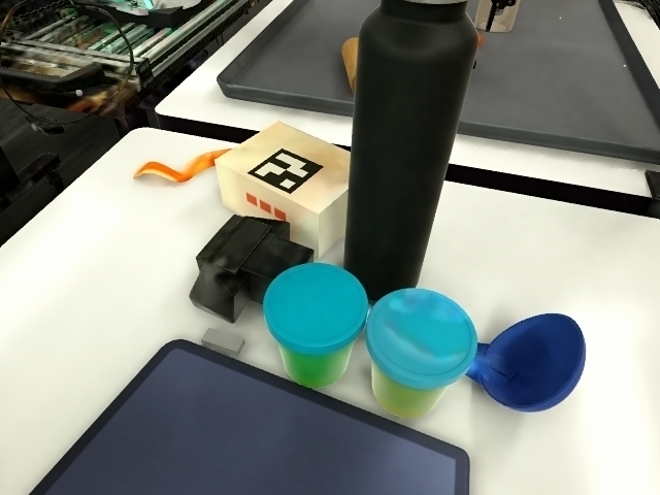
Input: The black flask at [419, 43] further away than the small grey block at [236, 348]? (yes/no)
Output: no
Input: How far into the scene is the blue scoop at [526, 371], counting from the camera in cm?
Output: approx. 34.6 centimetres
Input: How far is the spot at [57, 266] from where the picture was taken in cm?
Output: approx. 42.6 centimetres
Input: Compute the depth of the spot at [494, 486] in camera coordinates. [cm]
Output: approx. 30.0 centimetres
